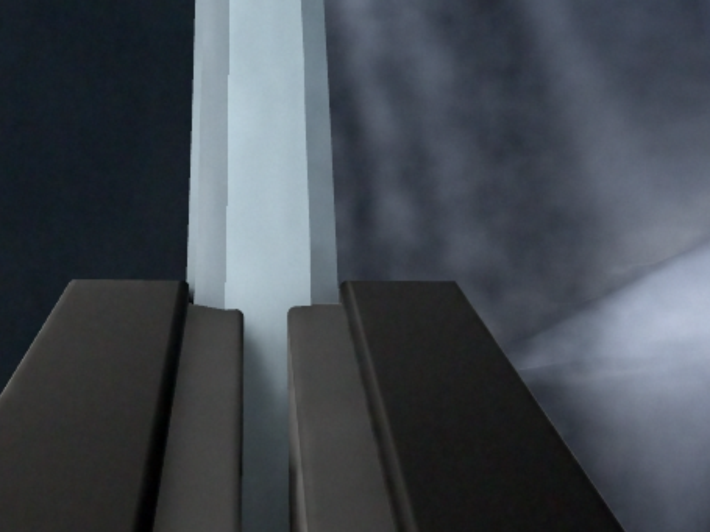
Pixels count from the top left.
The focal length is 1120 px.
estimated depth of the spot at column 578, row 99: 14.6 cm
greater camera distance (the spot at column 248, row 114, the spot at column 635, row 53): The spot at column 635, row 53
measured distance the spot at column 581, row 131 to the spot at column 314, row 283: 9.0 cm
